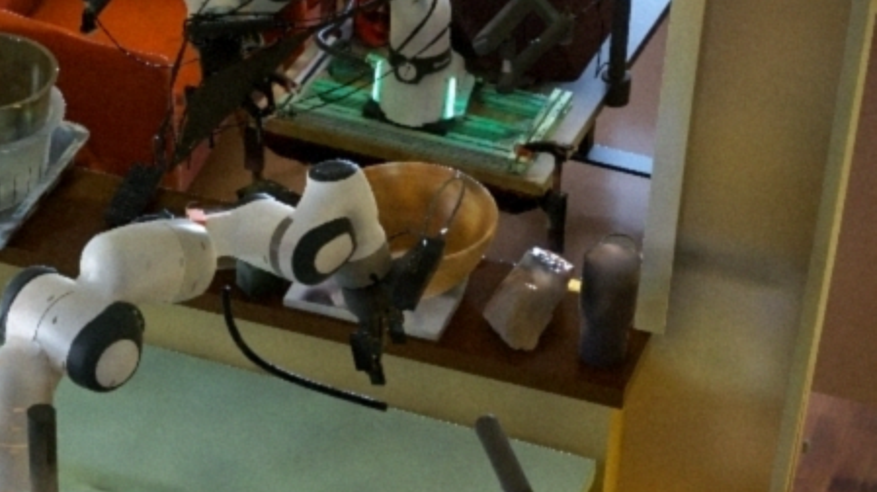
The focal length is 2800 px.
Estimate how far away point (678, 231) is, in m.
4.144
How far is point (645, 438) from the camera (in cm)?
438.7
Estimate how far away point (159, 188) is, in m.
4.571
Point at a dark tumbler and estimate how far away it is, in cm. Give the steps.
Position in the image: (606, 276)
Endpoints: (601, 366), (614, 244)
Size in pixels = sqrt((614 - 601)^2 + (366 - 244)^2) = 123 px
True size ≈ 18.8 cm
Depth = focal length * true size / size in pixels = 2800 * 18.8 / 123 = 428.0 cm
